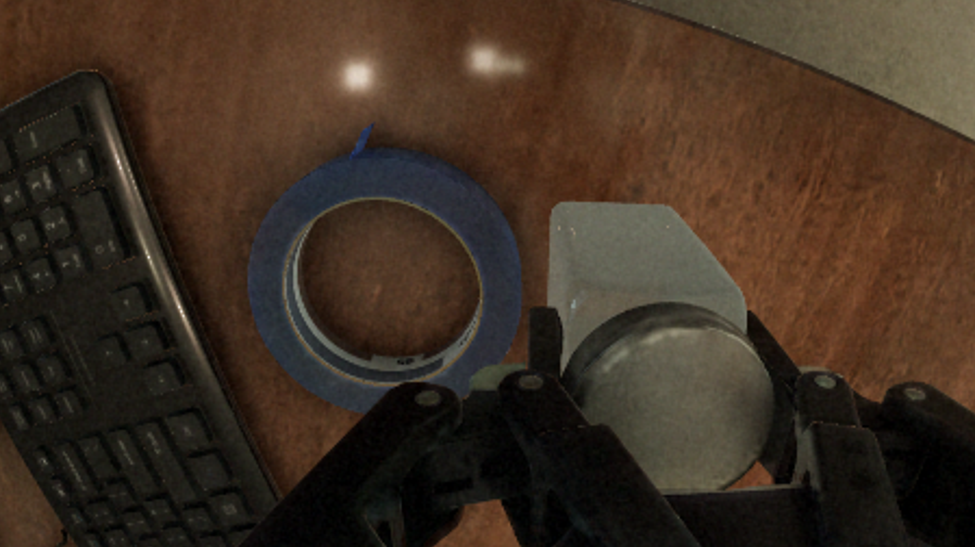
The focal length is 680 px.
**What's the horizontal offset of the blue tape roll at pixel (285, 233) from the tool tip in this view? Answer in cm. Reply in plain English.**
To be in line with the blue tape roll at pixel (285, 233), the fingertips should slide 12 centimeters left.

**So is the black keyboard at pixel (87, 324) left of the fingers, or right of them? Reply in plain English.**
To bring the tool in line with the black keyboard at pixel (87, 324), nudge it left.

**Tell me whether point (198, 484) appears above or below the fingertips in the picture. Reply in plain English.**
Point (198, 484) appears below the fingertips in the picture.

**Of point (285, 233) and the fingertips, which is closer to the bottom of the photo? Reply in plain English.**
The fingertips are nearer the bottom of the photo than point (285, 233).

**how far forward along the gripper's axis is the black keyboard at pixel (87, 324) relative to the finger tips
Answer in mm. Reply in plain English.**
The remaining forward travel before the fingers are even with the black keyboard at pixel (87, 324) is 93 millimeters.

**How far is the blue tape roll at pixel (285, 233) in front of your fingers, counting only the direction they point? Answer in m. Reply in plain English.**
To be level with the blue tape roll at pixel (285, 233), the gripper must still advance 0.09 meters.

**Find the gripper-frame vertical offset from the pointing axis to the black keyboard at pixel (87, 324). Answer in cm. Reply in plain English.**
The gripper's vertical error to the black keyboard at pixel (87, 324), expressed in its own frame, is 4 centimeters down.

